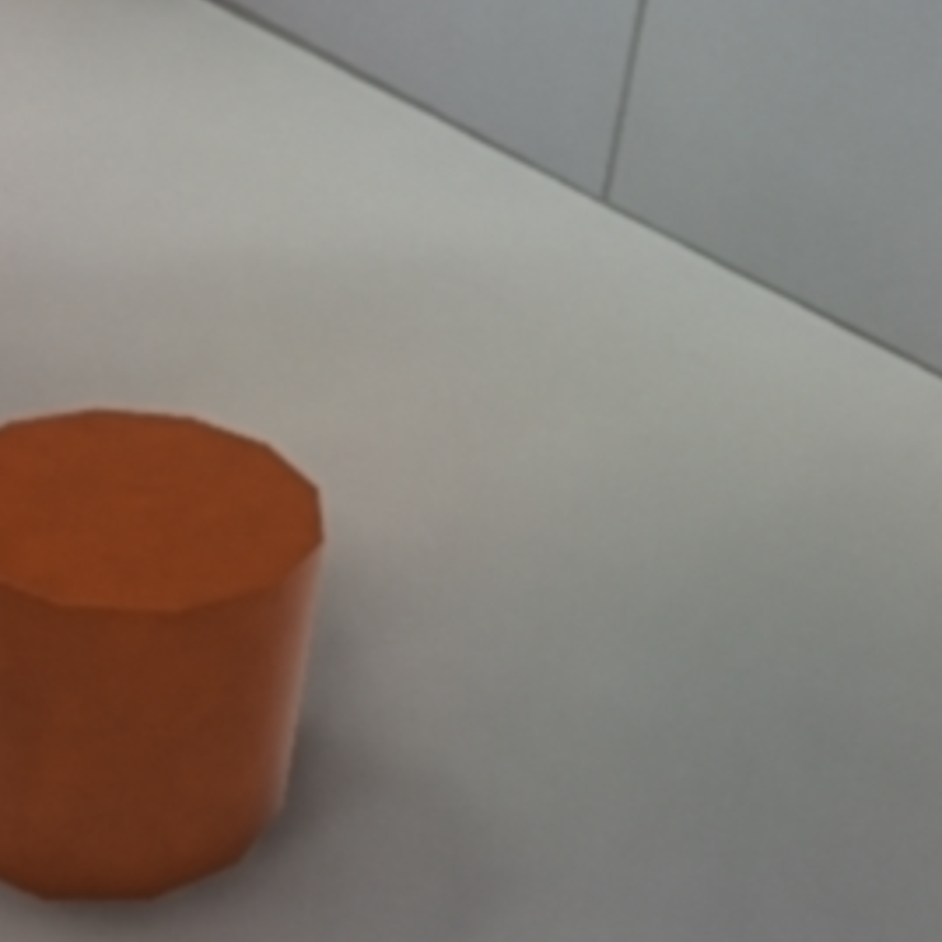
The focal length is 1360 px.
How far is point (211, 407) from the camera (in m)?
0.262
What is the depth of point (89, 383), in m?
0.261
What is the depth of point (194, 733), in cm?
14.4
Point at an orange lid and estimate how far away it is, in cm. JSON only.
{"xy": [134, 614], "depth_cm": 13.4}
